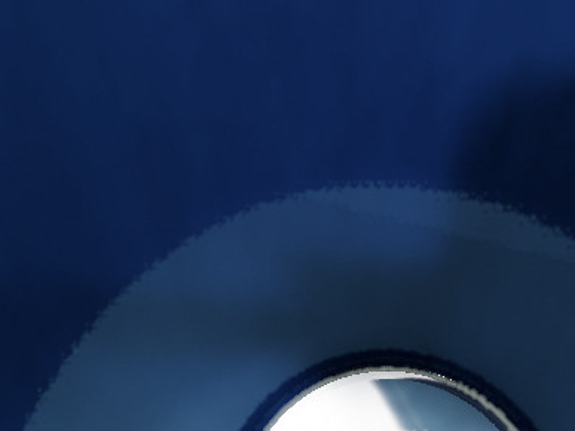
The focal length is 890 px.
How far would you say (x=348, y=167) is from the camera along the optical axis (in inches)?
4.03

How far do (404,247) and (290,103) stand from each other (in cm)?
3.1

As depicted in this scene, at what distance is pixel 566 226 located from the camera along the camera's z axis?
4.04 inches

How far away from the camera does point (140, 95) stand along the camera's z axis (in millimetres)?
79

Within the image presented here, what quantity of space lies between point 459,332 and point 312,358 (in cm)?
2.1

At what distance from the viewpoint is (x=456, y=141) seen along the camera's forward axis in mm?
100

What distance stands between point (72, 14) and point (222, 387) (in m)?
0.062

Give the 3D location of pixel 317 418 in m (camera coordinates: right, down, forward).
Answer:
(0.004, 0.029, 0.130)

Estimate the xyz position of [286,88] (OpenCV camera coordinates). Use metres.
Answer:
(0.000, -0.013, 0.090)

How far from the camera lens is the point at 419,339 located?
0.129 meters

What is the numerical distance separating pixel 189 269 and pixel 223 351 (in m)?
0.018

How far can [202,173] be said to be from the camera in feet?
0.302

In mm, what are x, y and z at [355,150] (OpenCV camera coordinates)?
(8, -7, 101)

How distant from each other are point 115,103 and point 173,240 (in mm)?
21

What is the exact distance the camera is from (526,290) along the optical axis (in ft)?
0.372

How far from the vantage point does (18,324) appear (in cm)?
7.4

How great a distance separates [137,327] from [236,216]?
0.016 meters

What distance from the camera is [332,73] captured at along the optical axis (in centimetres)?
9.1
